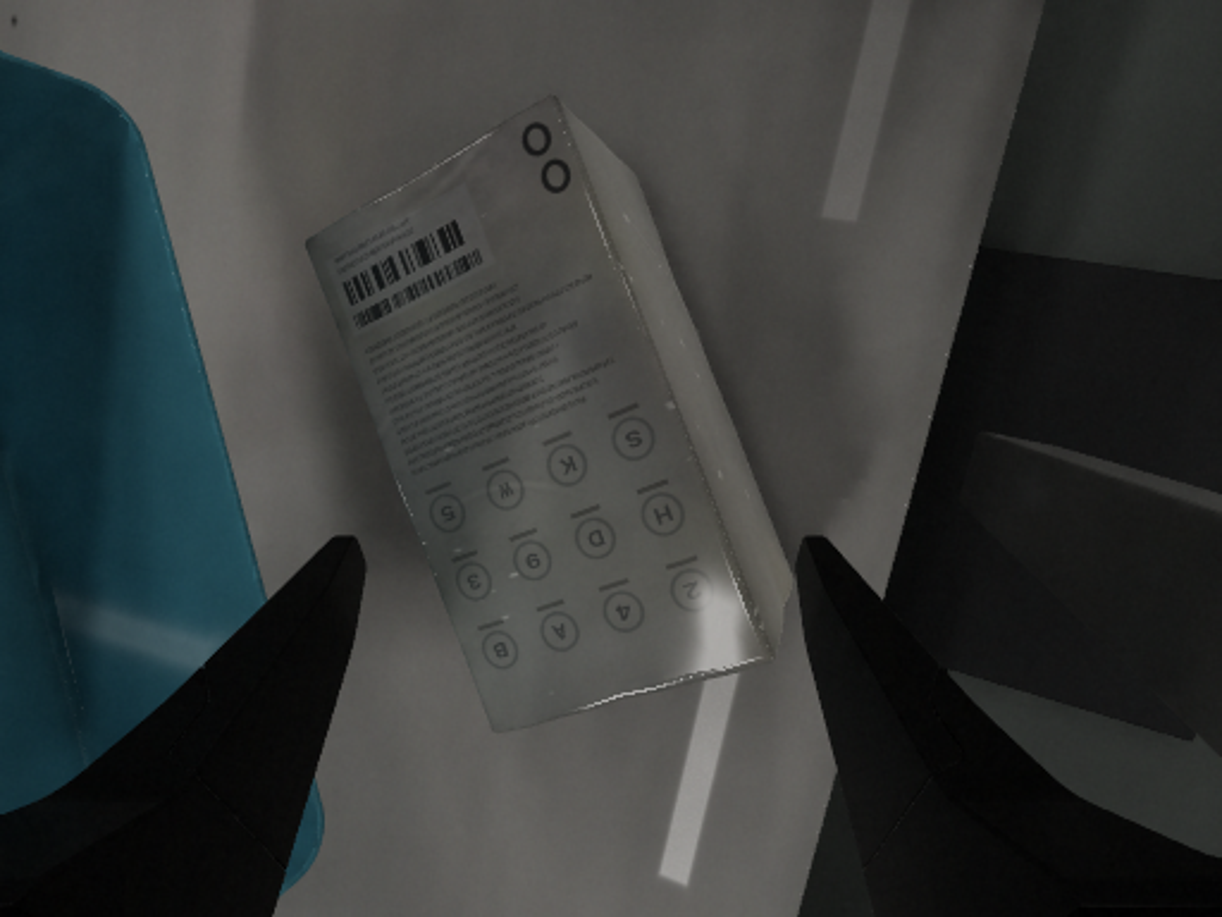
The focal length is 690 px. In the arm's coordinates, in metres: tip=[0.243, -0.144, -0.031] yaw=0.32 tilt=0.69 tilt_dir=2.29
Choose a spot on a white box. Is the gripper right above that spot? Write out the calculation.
White box: pixel (502, 471)
Spot straight below the gripper: (652, 503)
Gap right in the picture ≈ -0.046 m
Gap up in the picture ≈ 0.007 m
Picture right, in the arm's axes = (cos(yaw), sin(yaw)) = (cos(0.32), sin(0.32)) = (0.949, 0.315)
Picture up, in the arm's axes = (-sin(yaw), cos(yaw)) = (-0.315, 0.949)
Move = gap right × picture right + gap up × picture up = -0.046 × (0.949, 0.315) + 0.007 × (-0.315, 0.949) = (-0.046, -0.008) m
Target = tip + move = (0.243, -0.144) + (-0.046, -0.008) = (0.197, -0.152) m
Length of the move = √((-0.046)² + (-0.008)²) = 0.047 m
Lined up (within 0.02 m)? 0.047 ≥ 0.02, so no
